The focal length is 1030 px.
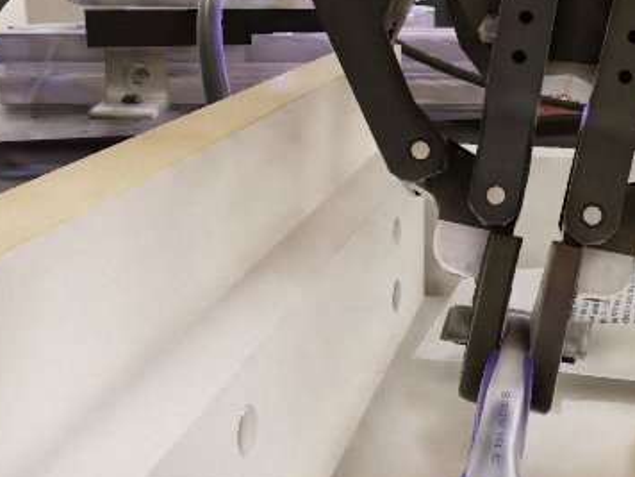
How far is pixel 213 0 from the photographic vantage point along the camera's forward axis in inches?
19.53

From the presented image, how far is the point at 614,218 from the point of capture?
0.705 ft

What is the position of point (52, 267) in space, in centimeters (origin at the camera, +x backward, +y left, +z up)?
(-15.1, 3.5, -0.4)

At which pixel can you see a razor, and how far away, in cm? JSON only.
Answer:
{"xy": [500, 440], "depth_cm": 19.4}

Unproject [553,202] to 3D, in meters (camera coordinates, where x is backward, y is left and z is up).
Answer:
(-0.332, -0.078, 0.012)

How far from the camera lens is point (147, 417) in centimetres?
16.1

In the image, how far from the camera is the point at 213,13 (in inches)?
19.12

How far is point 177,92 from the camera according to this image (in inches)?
24.22

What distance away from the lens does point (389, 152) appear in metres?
0.225

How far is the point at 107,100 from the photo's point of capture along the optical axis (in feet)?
2.001

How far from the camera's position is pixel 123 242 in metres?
0.171
